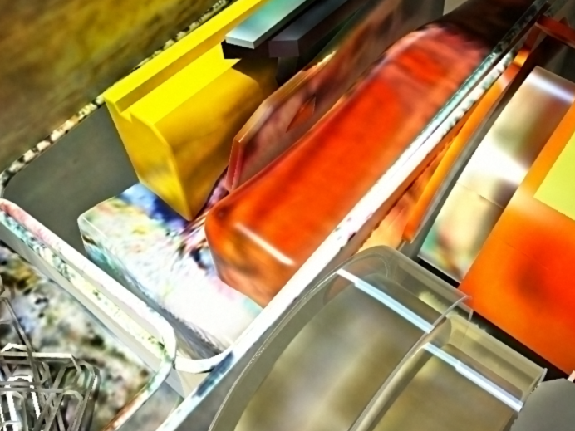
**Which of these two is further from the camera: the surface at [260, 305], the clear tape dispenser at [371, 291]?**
I'd go with the surface at [260, 305].

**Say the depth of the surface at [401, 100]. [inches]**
6.3 in, roughly.

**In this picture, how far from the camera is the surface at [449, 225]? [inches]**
It's about 5.3 in away.

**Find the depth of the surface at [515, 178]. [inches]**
Close to 5.0 in.

